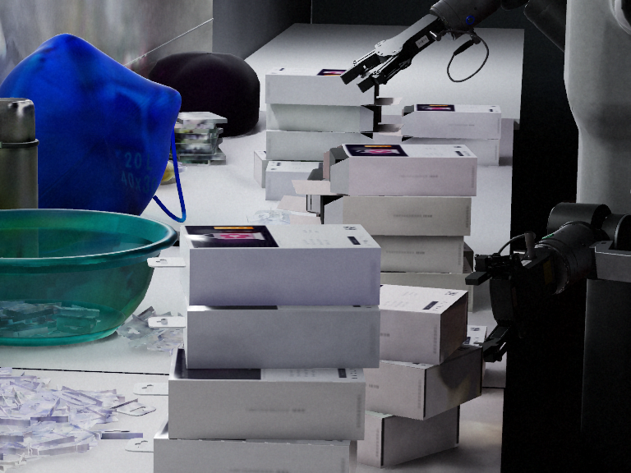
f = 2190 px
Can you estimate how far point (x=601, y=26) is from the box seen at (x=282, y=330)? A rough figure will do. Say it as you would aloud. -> seventy-five centimetres
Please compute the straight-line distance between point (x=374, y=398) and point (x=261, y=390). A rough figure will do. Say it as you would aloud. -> thirty-one centimetres
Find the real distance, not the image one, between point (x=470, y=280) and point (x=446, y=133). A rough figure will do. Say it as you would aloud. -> one hundred ninety centimetres
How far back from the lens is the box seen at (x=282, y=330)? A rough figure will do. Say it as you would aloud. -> one hundred eighty-three centimetres
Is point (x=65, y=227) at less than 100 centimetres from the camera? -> no
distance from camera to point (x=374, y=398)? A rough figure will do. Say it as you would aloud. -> two hundred nine centimetres
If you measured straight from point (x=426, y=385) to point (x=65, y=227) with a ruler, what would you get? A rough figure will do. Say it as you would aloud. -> eighty-five centimetres
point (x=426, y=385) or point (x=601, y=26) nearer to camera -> point (x=426, y=385)
